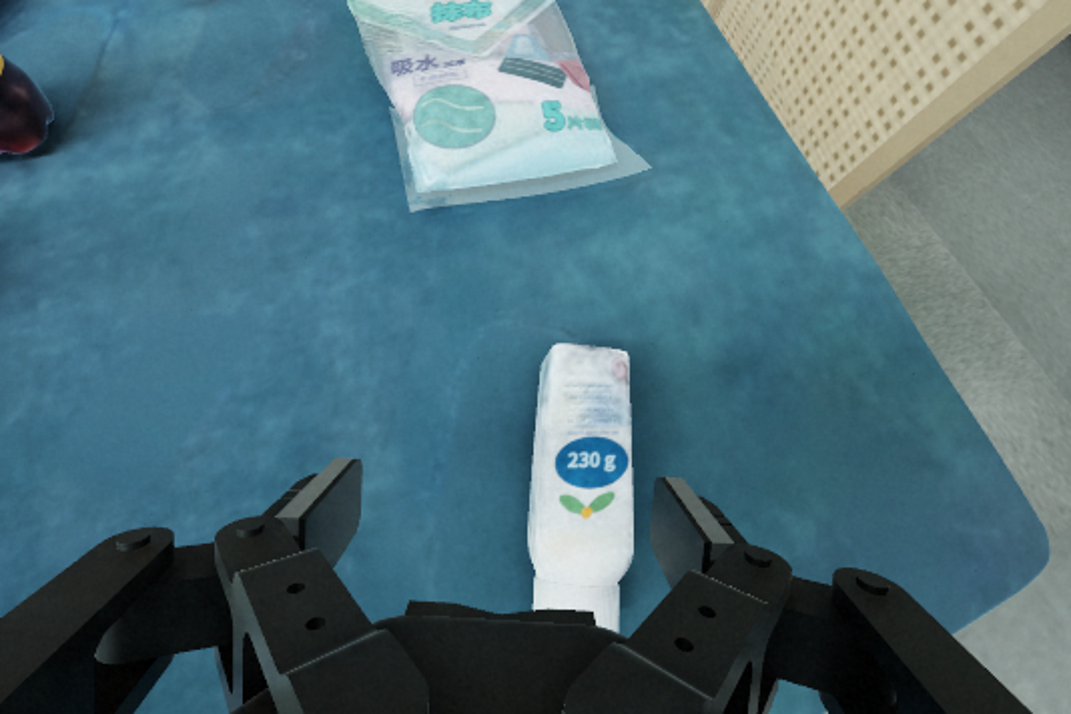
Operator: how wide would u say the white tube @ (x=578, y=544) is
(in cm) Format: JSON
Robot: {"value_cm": 4.9}
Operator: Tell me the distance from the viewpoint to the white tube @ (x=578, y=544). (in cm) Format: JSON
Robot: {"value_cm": 22.1}
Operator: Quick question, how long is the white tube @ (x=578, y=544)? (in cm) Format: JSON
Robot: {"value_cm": 11.4}
